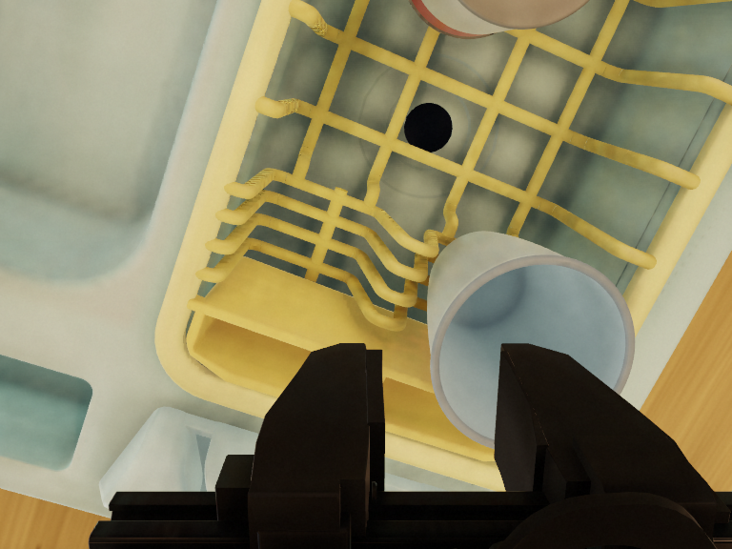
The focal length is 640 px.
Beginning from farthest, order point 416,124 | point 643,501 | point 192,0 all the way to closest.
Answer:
point 416,124 → point 192,0 → point 643,501

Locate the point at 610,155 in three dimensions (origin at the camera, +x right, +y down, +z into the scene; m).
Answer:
(0.077, -0.037, 0.201)

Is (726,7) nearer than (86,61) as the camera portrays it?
Yes

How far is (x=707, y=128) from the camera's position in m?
0.180

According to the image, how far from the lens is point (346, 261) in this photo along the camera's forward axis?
238mm

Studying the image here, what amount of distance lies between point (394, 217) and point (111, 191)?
0.334 feet

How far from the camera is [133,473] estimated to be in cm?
17.8

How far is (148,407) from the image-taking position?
191 mm

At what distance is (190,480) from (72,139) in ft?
0.404

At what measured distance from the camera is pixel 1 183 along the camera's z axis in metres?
0.220

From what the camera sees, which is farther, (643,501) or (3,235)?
(3,235)

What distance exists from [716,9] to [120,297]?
19.4 centimetres

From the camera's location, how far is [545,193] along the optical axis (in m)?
0.236

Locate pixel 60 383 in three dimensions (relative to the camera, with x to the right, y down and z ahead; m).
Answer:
(-0.108, 0.039, 0.227)

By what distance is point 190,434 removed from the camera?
190mm

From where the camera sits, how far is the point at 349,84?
0.218 m

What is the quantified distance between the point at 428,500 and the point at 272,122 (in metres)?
0.158

